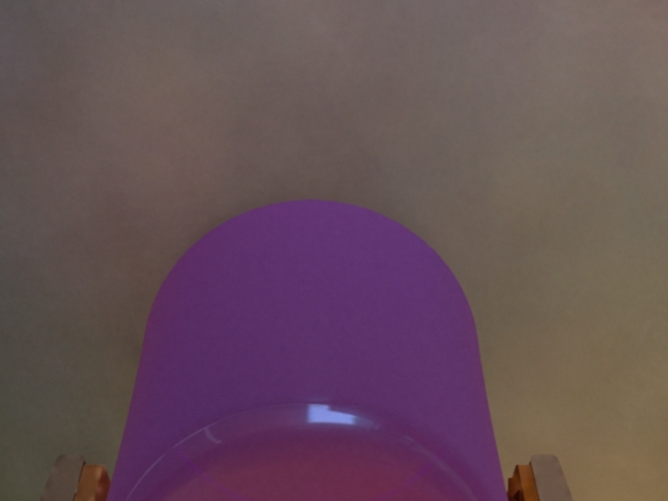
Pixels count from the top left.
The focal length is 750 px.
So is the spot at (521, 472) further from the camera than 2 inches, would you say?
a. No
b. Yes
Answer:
b
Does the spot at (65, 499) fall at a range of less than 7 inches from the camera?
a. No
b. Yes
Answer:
b
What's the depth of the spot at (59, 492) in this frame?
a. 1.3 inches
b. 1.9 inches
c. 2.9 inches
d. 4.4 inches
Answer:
d
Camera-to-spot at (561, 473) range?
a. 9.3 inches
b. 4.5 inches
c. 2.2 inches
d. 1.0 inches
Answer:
b
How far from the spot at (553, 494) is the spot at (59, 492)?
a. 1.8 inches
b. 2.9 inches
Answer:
b
